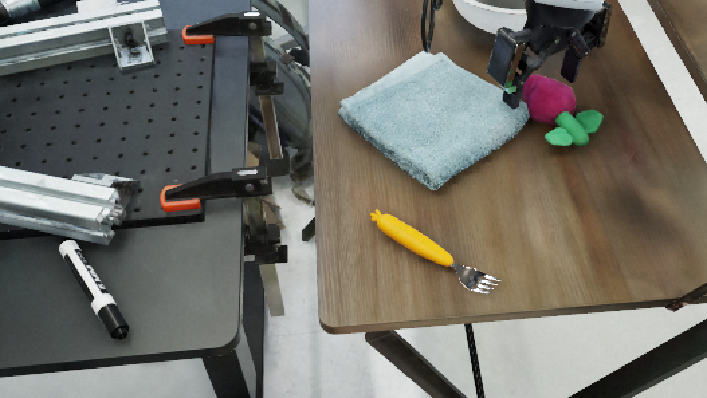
**Question:** What is the true 3D distance from the pink plush radish at pixel 539,99 to the light blue cloth at pixel 450,126? Roughly is fine. Use a full sentence.
**Answer:** As the crow flies, the pink plush radish at pixel 539,99 to the light blue cloth at pixel 450,126 is 0.11 m.

**Question:** Is the light blue cloth at pixel 450,126 located more distant from the camera compared to the board marker at pixel 109,319?
**Answer:** Yes.

**Question:** Report the depth value at the orange handled fork at pixel 423,248. Roughly is fine. Use a full sentence.
**Answer:** The orange handled fork at pixel 423,248 lies at roughly 0.70 m from the camera.

**Question:** Depth comparison between pixel 179,328 and the pink plush radish at pixel 539,99: which is farther? Use a full sentence.
**Answer:** For pixel 179,328 versus the pink plush radish at pixel 539,99, the deeper object is the pink plush radish at pixel 539,99.

**Question:** What's the camera's distance to pixel 493,82? Roughly is fine. Tell me briefly.
**Answer:** Pixel 493,82 sits 0.88 m from the camera.

